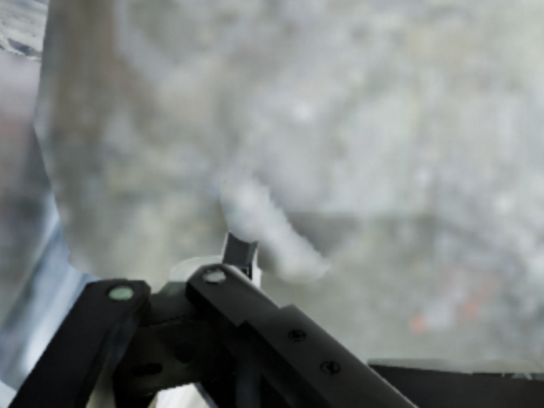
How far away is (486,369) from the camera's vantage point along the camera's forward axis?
9.7 cm

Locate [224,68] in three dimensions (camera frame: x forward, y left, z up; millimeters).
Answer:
(156, 13, 38)

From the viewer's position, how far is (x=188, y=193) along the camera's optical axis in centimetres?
16.4

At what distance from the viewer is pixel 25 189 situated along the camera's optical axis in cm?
62.4

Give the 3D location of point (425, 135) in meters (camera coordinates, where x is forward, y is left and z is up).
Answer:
(0.139, -0.037, 0.017)

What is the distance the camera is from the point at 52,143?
18.6 cm

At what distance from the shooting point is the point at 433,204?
138mm

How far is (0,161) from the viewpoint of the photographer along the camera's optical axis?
24.73 inches

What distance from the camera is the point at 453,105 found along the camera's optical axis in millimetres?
136

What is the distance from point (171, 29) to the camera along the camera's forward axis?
0.532ft

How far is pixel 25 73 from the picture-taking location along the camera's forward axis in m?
0.622

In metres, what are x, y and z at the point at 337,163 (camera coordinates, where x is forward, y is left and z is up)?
(0.143, -0.016, 0.011)
